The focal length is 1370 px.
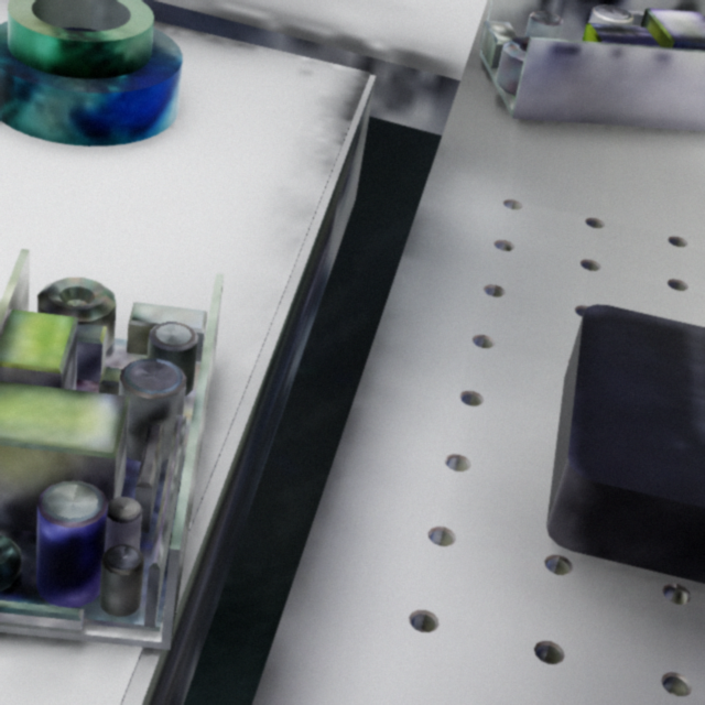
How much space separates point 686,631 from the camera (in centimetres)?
27.9

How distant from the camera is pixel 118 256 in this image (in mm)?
398

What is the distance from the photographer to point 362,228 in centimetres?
191.1

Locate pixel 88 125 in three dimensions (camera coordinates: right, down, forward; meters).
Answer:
(-0.086, -0.074, 0.444)

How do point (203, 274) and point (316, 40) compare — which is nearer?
point (203, 274)

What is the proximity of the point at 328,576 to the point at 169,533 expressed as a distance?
38 millimetres

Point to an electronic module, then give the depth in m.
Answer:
[110,579], 0.274 m

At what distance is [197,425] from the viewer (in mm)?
296

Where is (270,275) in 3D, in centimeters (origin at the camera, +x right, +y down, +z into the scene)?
(-2.4, -2.3, 40.2)

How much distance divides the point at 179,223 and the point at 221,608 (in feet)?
3.05

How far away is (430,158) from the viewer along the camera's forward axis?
2.11 m

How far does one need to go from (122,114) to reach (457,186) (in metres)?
0.11

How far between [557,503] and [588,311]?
0.203ft

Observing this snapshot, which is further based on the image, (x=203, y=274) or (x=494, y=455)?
(x=203, y=274)

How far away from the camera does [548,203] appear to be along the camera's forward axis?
0.42m

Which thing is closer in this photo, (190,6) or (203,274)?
(203,274)

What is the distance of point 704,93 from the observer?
46.9cm

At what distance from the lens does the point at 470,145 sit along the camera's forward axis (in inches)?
17.42

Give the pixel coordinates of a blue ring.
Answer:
[149,100]
